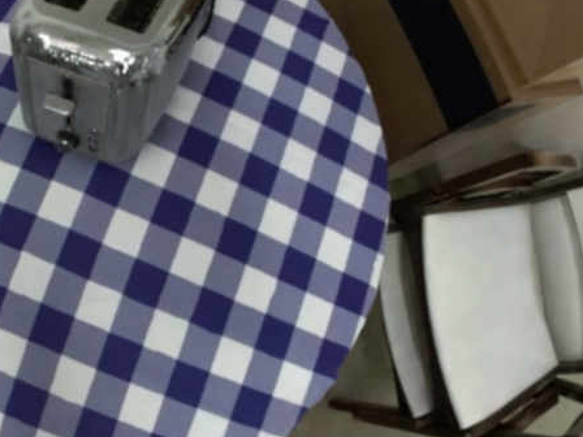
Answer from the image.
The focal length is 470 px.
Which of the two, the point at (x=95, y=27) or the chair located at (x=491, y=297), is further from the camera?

the chair located at (x=491, y=297)

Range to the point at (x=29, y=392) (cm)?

41.3 centimeters

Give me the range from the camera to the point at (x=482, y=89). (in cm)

84.2 centimeters

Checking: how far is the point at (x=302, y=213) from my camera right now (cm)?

58.0 centimeters

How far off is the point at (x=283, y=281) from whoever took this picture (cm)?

55.2 centimeters

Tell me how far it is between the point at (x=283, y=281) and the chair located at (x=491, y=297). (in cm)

59.1 centimeters

